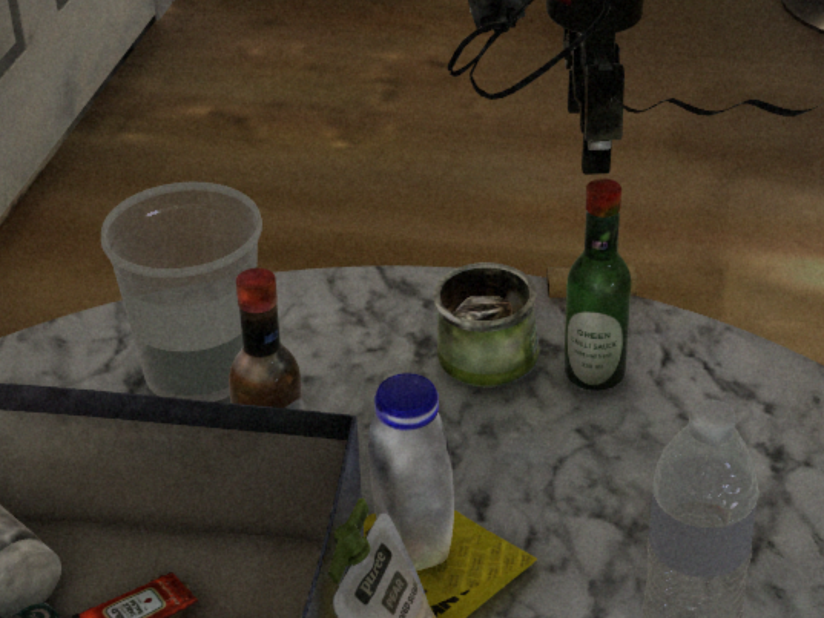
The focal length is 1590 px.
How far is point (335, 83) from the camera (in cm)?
311.9
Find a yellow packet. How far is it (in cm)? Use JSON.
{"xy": [442, 589], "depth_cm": 105.7}
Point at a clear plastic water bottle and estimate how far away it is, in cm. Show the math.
Position in the image: (698, 572)
Endpoints: (649, 526), (751, 536)
Size in the image = sqrt((751 - 649)^2 + (536 - 526)^2) = 102 px
Actual size ≈ 6.2 cm
Distance = focal length * actual size / size in the image = 1590 * 6.2 / 102 = 96.6 cm
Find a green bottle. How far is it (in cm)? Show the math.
Position in the image: (583, 338)
Endpoints: (566, 299), (630, 302)
Size in the image = sqrt((630 - 566)^2 + (302 - 299)^2) = 64 px
Actual size ≈ 4.8 cm
Distance = focal length * actual size / size in the image = 1590 * 4.8 / 64 = 119.2 cm
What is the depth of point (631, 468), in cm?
116.7
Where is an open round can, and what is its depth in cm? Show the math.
Position in the image: (476, 304)
Endpoints: (483, 262), (489, 386)
Size in the image = sqrt((489 - 483)^2 + (386 - 262)^2) = 124 px
Actual size ≈ 10.1 cm
Distance = focal length * actual size / size in the image = 1590 * 10.1 / 124 = 129.5 cm
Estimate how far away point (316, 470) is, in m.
1.05
